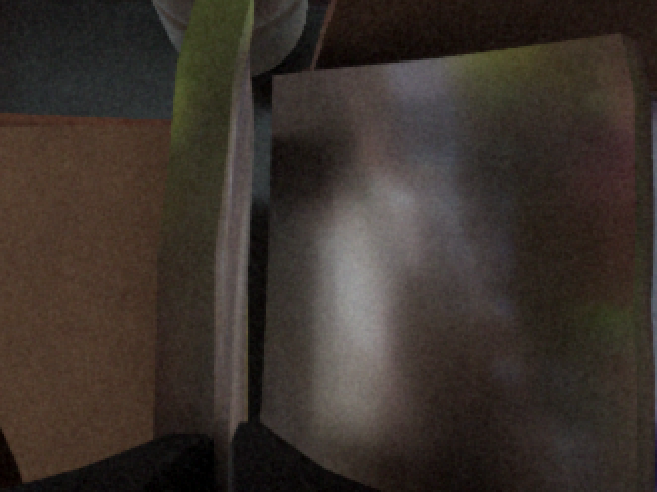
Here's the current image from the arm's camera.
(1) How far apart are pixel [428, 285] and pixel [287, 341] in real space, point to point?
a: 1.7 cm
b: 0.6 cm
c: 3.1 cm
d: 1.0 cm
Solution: c
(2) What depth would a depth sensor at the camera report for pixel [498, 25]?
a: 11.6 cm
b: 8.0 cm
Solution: a
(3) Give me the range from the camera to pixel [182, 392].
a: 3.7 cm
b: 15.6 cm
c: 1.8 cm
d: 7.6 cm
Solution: d
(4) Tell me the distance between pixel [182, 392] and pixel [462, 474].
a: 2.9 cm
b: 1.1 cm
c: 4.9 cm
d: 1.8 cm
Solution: c
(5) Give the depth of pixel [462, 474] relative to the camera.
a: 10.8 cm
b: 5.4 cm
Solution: a
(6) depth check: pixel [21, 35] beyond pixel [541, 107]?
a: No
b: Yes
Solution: b
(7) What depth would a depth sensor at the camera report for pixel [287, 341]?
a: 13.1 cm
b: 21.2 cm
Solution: a
